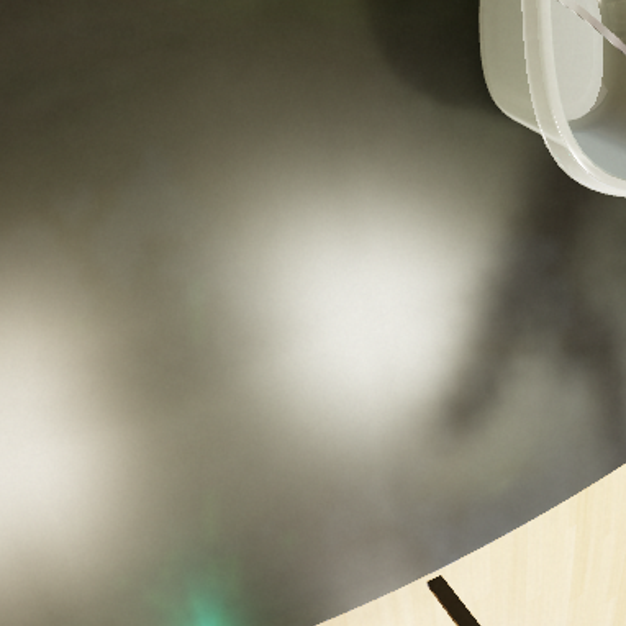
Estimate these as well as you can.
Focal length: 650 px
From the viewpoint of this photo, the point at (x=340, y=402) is 14.4 in away.
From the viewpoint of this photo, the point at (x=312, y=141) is 12.4 in away.
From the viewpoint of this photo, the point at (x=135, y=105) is 10.9 in away.
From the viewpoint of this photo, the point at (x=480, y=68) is 13.2 in away.
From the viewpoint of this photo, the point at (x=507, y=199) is 14.4 in away.
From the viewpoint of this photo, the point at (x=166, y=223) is 11.8 in away.
